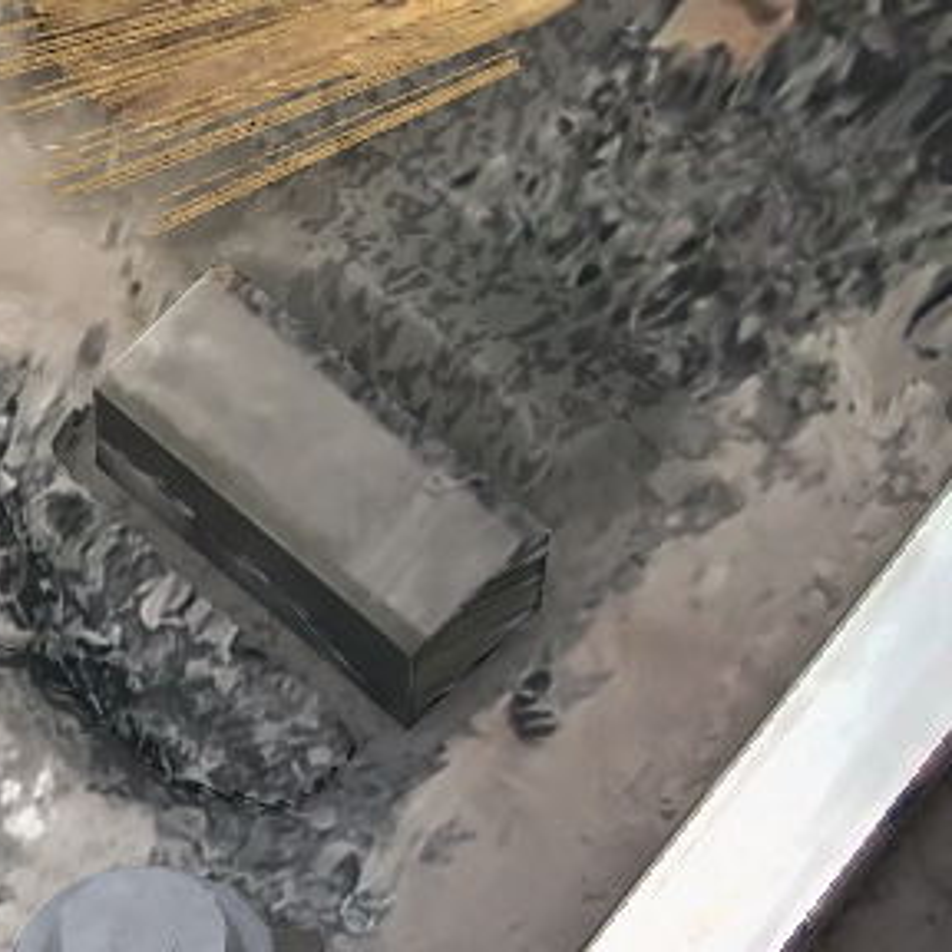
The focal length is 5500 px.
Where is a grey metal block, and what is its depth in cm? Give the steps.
Pixel: (229, 401)
Edge pixels: (138, 340), (498, 647)
Apparent size = √((498 - 138)² + (647 - 340)²) = 473 px
Real size ≈ 21.2 cm
Depth = focal length · real size / apparent size = 5500 · 21.2 / 473 = 246.5 cm
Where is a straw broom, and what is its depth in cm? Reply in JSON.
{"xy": [133, 61], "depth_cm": 261.0}
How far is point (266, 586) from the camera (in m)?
2.486
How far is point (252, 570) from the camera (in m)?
2.484
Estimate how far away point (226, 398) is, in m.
2.462
